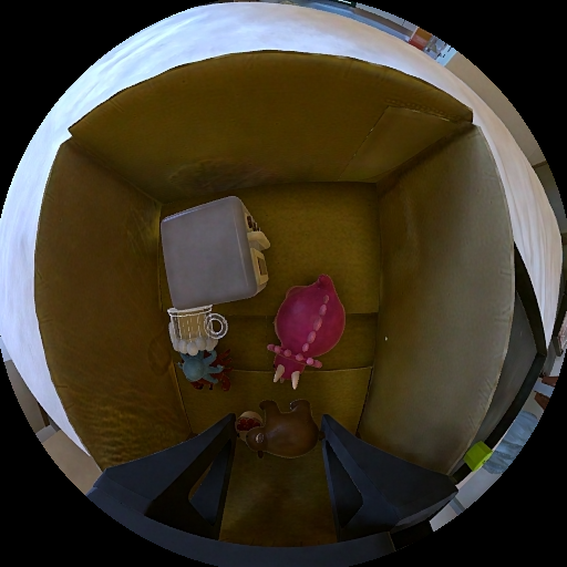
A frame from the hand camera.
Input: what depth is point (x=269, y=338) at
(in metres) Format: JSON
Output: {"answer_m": 0.117}
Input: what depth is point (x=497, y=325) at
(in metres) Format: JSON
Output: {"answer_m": 0.031}
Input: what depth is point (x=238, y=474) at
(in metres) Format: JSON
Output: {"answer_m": 0.086}
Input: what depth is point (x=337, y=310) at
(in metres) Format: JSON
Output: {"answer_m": 0.084}
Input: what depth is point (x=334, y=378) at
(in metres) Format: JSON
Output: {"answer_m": 0.114}
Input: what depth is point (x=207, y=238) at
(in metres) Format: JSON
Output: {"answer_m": 0.069}
